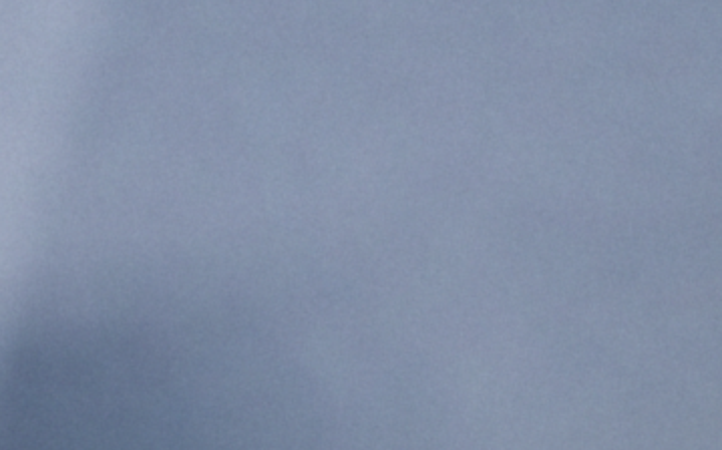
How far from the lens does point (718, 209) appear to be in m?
0.215

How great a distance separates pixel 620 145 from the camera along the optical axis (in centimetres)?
21.5

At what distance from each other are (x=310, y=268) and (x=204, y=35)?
3.2cm

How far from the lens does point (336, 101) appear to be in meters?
0.214

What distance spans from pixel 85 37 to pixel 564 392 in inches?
2.89

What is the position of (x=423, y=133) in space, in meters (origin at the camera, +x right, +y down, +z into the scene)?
(0.008, -0.011, 0.214)

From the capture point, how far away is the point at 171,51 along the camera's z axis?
0.213m

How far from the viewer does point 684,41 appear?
216 mm

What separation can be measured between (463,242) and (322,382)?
24 millimetres

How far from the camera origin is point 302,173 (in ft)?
0.699

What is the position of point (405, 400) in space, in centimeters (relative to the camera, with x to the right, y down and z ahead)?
(0.5, 2.2, 21.2)

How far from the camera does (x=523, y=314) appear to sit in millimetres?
213

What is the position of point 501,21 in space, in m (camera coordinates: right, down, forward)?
(0.017, -0.025, 0.215)

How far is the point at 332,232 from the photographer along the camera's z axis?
213 millimetres

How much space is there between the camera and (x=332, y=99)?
214mm
